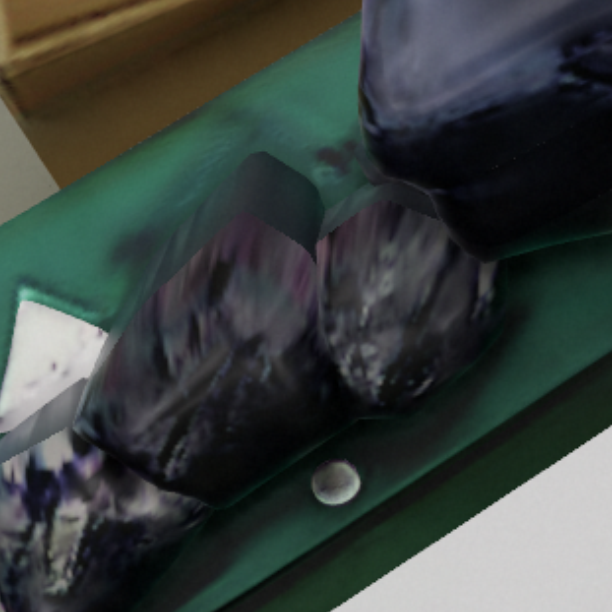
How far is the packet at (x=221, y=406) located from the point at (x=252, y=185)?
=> 22.6 cm
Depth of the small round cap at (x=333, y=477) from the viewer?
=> 92.3 cm
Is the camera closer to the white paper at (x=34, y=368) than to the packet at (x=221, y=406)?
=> No
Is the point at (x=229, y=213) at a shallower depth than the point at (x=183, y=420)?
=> No
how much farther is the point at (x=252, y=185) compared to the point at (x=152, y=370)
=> 14.4 cm
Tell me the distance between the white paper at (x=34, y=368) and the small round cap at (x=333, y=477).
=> 25.3 cm
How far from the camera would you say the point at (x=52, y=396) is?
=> 100.7 cm
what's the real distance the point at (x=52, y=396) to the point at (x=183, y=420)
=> 18.8 cm
